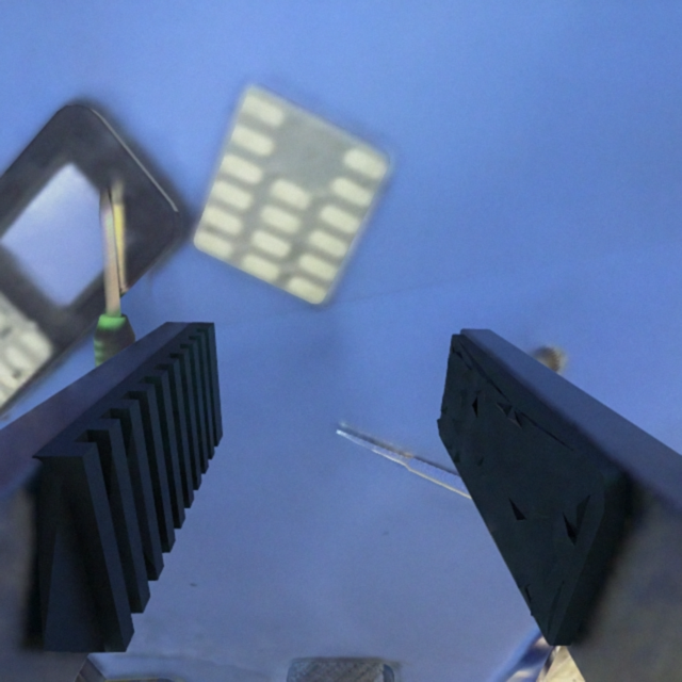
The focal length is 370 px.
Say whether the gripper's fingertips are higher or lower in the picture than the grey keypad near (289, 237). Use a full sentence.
In the picture, the gripper's fingertips appear lower than the grey keypad near (289, 237).
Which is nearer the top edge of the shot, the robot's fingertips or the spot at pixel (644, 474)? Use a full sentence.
The robot's fingertips are nearer the top of the shot than the spot at pixel (644, 474).
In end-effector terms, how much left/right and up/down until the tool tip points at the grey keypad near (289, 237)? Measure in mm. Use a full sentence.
Getting the TCP in line with the grey keypad near (289, 237) takes 11 mm to the left and 25 mm up.
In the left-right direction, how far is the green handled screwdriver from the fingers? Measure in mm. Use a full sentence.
The left/right gap between the gripper fingers and the green handled screwdriver measures 63 mm to the left.
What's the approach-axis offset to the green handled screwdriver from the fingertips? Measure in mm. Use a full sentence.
For the fingertips to be even with the green handled screwdriver, the arm must advance 44 mm.
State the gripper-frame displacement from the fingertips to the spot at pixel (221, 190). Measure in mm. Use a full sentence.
The displacement from the fingertips to the spot at pixel (221, 190) in the end-effector frame is 30 mm to the left, 38 mm up and 51 mm forward.
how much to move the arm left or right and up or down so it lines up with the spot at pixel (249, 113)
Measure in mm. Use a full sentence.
To point right at the spot at pixel (249, 113), I need to shift 20 mm to the left and 58 mm up.
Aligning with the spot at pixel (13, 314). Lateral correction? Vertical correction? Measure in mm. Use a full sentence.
Lining the jaws up with the spot at pixel (13, 314) requires a translation of 101 mm to the left and 1 mm up.
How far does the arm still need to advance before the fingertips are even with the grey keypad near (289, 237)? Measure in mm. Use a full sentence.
The axial distance from the jaws to the grey keypad near (289, 237) is 49 mm.
